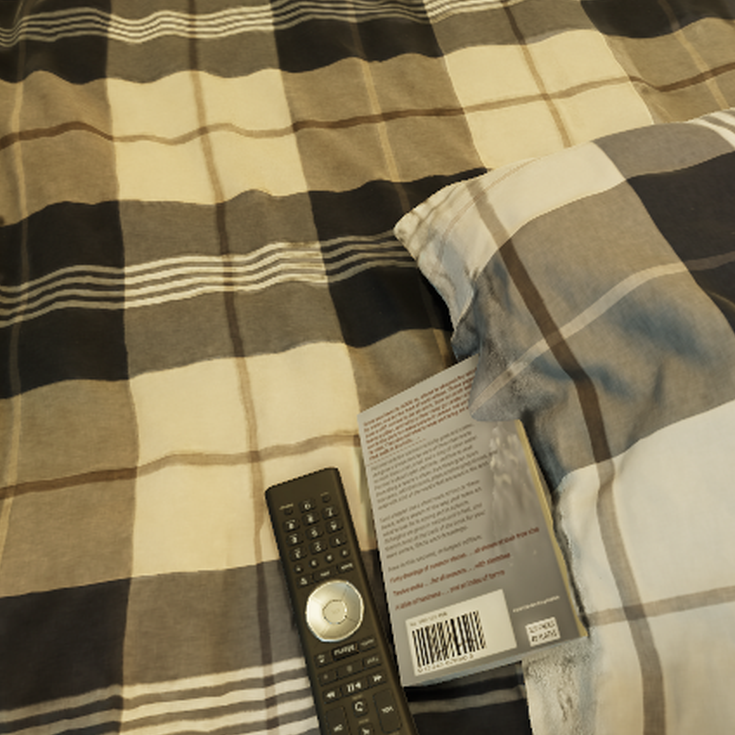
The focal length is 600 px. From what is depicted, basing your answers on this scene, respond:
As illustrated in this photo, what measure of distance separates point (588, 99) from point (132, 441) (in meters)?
0.470

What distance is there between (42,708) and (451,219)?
1.242ft

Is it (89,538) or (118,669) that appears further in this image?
(89,538)

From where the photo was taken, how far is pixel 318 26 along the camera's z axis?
0.611 metres

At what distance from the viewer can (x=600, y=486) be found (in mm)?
277

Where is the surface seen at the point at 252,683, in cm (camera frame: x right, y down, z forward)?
(-6.5, 18.2, 33.1)

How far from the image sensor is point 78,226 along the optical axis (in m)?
0.495

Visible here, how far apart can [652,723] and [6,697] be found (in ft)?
1.068

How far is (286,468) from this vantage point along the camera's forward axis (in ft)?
1.332

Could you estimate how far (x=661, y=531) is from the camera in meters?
0.248

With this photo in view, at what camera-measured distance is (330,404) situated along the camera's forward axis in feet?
1.384

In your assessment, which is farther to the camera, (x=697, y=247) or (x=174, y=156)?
(x=174, y=156)

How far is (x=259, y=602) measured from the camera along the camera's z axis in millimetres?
359

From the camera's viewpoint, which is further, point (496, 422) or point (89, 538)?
point (89, 538)

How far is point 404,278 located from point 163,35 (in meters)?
0.353

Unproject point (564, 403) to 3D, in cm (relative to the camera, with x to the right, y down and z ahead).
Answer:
(10.3, 2.0, 30.6)

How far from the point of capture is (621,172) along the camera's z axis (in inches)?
13.30
